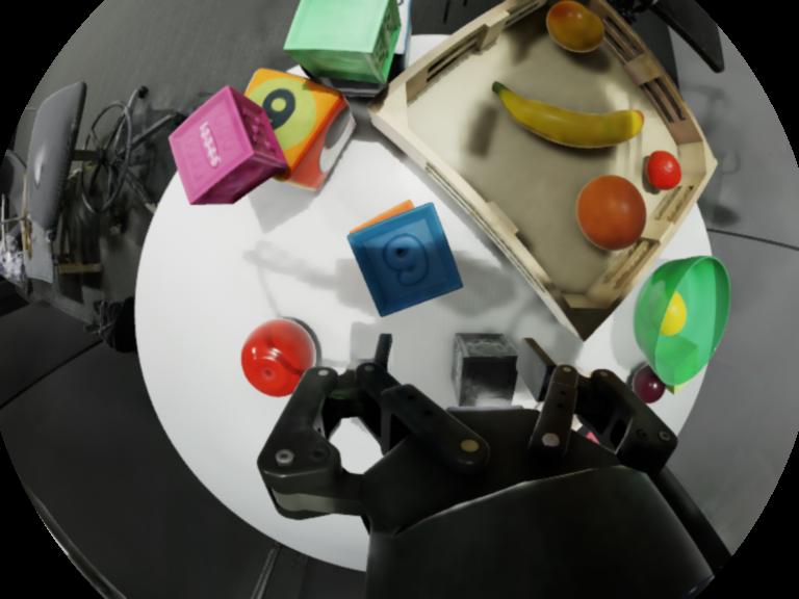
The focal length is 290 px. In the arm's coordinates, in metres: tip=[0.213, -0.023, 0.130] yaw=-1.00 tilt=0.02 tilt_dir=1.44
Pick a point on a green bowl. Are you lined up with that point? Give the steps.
Green bowl: pixel (710, 308)
Spot straight below the gripper: (438, 293)
Offset right in the image ≈ 0.356 m
Offset up in the image ≈ 0.019 m (as if seen from straight overhead; perspective puts the point's pixel below the landing spot)
Image right, in the arm's axes = (cos(yaw), sin(yaw)) = (cos(-1.00), sin(-1.00)) = (0.540, -0.841)
Image up, in the arm's axes = (-sin(yaw), cos(yaw)) = (0.841, 0.540)
Move = offset right · image right + offset up · image up = 0.356 · (0.540, -0.841) + 0.019 · (0.841, 0.540) = (0.208, -0.289) m
Goal = tip + move = (0.213, -0.023) + (0.208, -0.289) = (0.421, -0.312) m
Distance to move = √(0.208² + (-0.289)²) = 0.356 m
Lined up (within 0.02 m)? 0.356 ≥ 0.02, so no
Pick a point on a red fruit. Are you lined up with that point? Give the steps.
Red fruit: pixel (284, 348)
Spot straight below the gripper: (438, 293)
Offset right in the image ≈ -0.134 m
Offset up in the image ≈ -0.040 m
Image right, in the arm's axes = (cos(yaw), sin(yaw)) = (cos(-1.00), sin(-1.00)) = (0.540, -0.841)
Image up, in the arm's axes = (-sin(yaw), cos(yaw)) = (0.841, 0.540)
Move = offset right · image right + offset up · image up = -0.134 · (0.540, -0.841) + (-0.040) · (0.841, 0.540) = (-0.106, 0.091) m
Goal = tip + move = (0.213, -0.023) + (-0.106, 0.091) = (0.107, 0.068) m
Distance to move = √((-0.106)² + 0.091²) = 0.140 m
Lined up (within 0.02 m)? 0.140 ≥ 0.02, so no
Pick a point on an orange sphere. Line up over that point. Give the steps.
Orange sphere: pixel (624, 209)
Spot straight below the gripper: (438, 293)
Offset right in the image ≈ 0.144 m
Offset up in the image ≈ 0.100 m
Image right, in the arm's axes = (cos(yaw), sin(yaw)) = (cos(-1.00), sin(-1.00)) = (0.540, -0.841)
Image up, in the arm's axes = (-sin(yaw), cos(yaw)) = (0.841, 0.540)
Move = offset right · image right + offset up · image up = 0.144 · (0.540, -0.841) + 0.100 · (0.841, 0.540) = (0.162, -0.067) m
Goal = tip + move = (0.213, -0.023) + (0.162, -0.067) = (0.375, -0.090) m
Distance to move = √(0.162² + (-0.067)²) = 0.175 m
Already lined up (within 0.02 m)? 0.175 ≥ 0.02, so no
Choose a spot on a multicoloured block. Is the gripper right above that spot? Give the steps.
Multicoloured block: pixel (304, 107)
Spot straight below the gripper: (438, 293)
Offset right in the image ≈ -0.107 m
Offset up in the image ≈ 0.151 m
Image right, in the arm's axes = (cos(yaw), sin(yaw)) = (cos(-1.00), sin(-1.00)) = (0.540, -0.841)
Image up, in the arm's axes = (-sin(yaw), cos(yaw)) = (0.841, 0.540)
Move = offset right · image right + offset up · image up = -0.107 · (0.540, -0.841) + 0.151 · (0.841, 0.540) = (0.069, 0.172) m
Goal = tip + move = (0.213, -0.023) + (0.069, 0.172) = (0.282, 0.149) m
Distance to move = √(0.069² + 0.172²) = 0.185 m
Lined up (within 0.02 m)? 0.185 ≥ 0.02, so no
